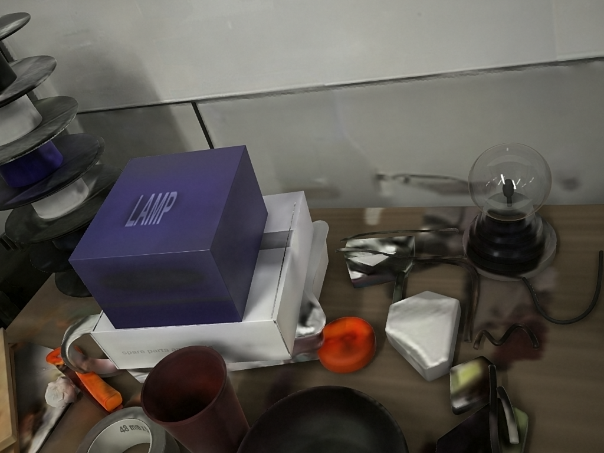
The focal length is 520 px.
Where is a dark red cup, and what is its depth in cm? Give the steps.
Pixel: (207, 423)
Opposite edges: (152, 421), (234, 390)
Apparent span = sqrt((234 - 152)^2 + (421 - 390)^2) = 88 px
Actual span ≈ 8.2 cm
Distance = focal length * actual span / apparent span = 520 * 8.2 / 88 = 48.5 cm
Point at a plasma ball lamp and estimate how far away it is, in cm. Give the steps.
Pixel: (521, 230)
Opposite edges: (509, 142), (509, 281)
Apparent span = 281 - 142 = 139 px
Actual span ≈ 17.7 cm
Distance = focal length * actual span / apparent span = 520 * 17.7 / 139 = 66.2 cm
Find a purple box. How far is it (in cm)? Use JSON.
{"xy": [187, 262], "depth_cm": 48.4}
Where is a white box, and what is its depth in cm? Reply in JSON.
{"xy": [281, 294], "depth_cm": 54.9}
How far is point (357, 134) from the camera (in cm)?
85.5
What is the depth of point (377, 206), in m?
0.947
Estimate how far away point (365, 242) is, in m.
0.706
